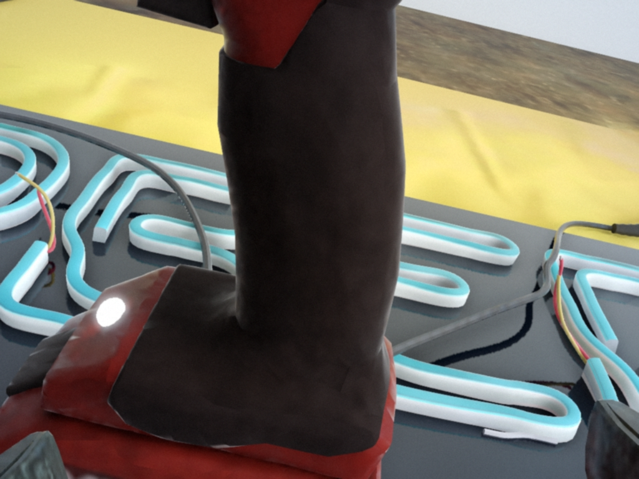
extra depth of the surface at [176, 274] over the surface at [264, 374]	3.0 centimetres
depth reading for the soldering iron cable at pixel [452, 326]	28.5 centimetres
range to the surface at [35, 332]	24.5 centimetres
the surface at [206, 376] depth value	15.4 centimetres
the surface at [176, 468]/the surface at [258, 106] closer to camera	the surface at [258, 106]
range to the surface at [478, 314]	29.5 centimetres
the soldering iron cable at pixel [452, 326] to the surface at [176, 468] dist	16.0 centimetres
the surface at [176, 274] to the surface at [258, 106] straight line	7.7 centimetres
